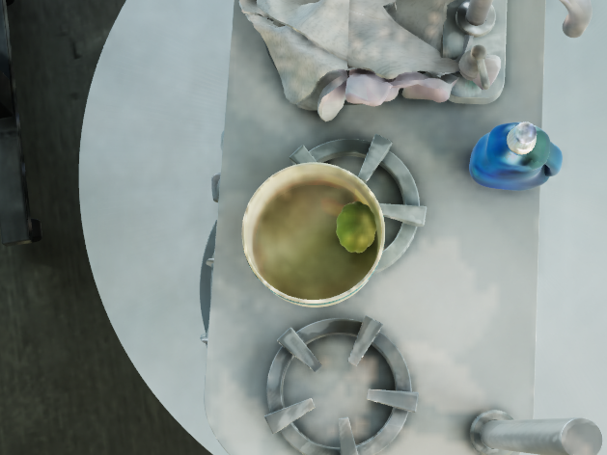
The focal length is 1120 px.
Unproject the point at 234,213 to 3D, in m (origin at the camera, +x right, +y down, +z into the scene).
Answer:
(-0.065, -0.013, 1.057)

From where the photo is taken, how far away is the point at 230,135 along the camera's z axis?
107.1 centimetres

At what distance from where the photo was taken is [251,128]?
1072mm

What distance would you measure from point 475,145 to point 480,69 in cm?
8.1

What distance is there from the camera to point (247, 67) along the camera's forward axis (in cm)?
108.3

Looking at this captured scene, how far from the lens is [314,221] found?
1024 millimetres

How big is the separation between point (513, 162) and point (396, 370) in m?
0.215

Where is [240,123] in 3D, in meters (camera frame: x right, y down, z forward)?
(-0.060, -0.099, 1.073)

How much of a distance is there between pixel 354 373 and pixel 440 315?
95 millimetres

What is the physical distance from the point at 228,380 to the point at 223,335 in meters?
0.041

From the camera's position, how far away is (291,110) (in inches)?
42.28

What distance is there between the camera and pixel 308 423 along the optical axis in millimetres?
1019

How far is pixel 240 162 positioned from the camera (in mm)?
1066

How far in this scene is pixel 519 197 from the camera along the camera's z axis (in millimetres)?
1051

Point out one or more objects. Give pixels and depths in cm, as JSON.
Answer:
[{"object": "cream pot", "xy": [310, 268], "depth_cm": 101.6}, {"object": "green vegetable", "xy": [354, 222], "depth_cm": 98.2}, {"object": "blue bottle", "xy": [520, 168], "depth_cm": 96.7}, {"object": "grey cloth towel", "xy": [353, 27], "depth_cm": 105.3}]
